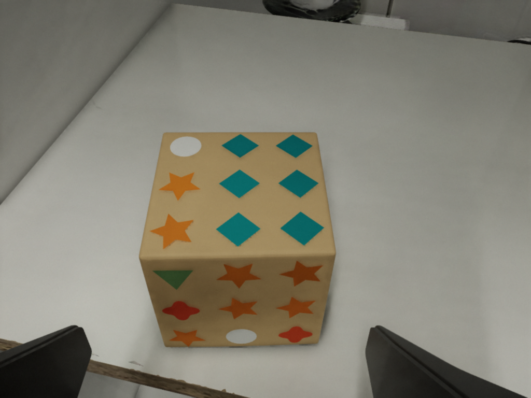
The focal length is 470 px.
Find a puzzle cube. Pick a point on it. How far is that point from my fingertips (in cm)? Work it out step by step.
Where the fingertips would meet: pixel (227, 337), depth ≈ 12.1 cm
Puzzle cube: pixel (261, 281), depth ≈ 14.2 cm
Forward = object depth - fingertip depth = 14.2 - 12.1 = 2.1 cm
Right of the fingertips ≈ 0.8 cm
Down from the fingertips ≈ -1.1 cm
Straight-line distance = √(forward² + right² + down²) = √(2.1² + 0.8² + (-1.1)²) = 2.5 cm
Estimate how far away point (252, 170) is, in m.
0.16
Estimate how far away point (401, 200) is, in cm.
22.9
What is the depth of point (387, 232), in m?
0.21
